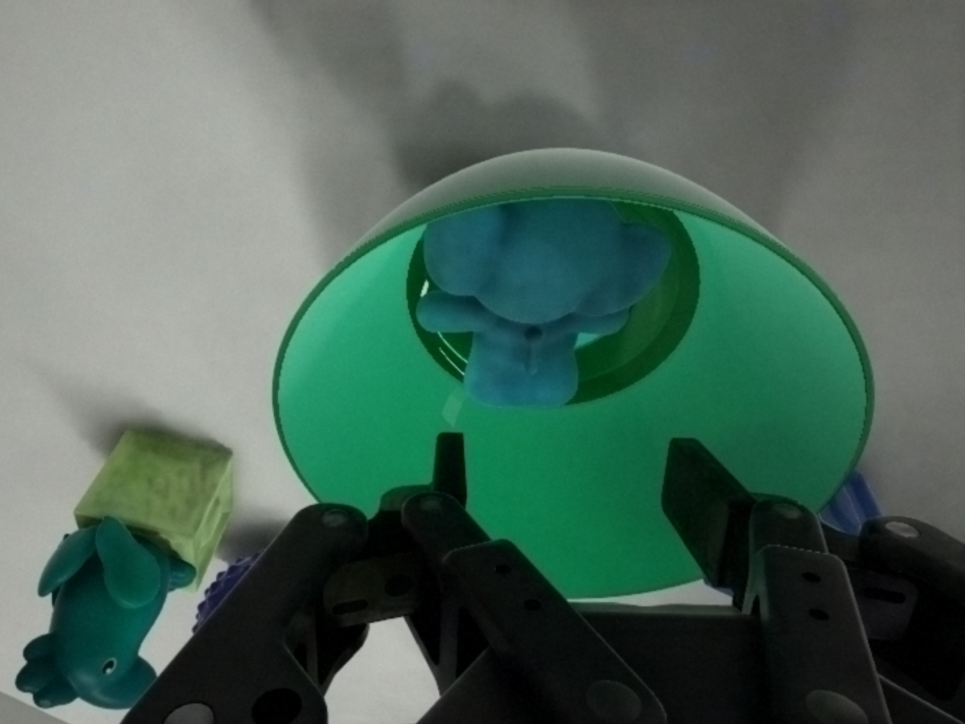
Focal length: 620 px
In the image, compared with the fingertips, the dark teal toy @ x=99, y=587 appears lower.
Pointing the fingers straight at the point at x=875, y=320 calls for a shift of 12.3 cm right and 2.5 cm up.
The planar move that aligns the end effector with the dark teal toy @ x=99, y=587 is 17.6 cm left and 8.7 cm down.
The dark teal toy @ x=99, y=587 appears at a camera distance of 25.7 cm.
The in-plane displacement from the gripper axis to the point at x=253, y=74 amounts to 9.1 cm left and 10.4 cm up.
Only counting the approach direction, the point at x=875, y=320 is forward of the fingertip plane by 6.5 cm.
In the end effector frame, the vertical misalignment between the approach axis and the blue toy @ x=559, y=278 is 4.7 cm up.
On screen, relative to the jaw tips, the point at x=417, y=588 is lower.
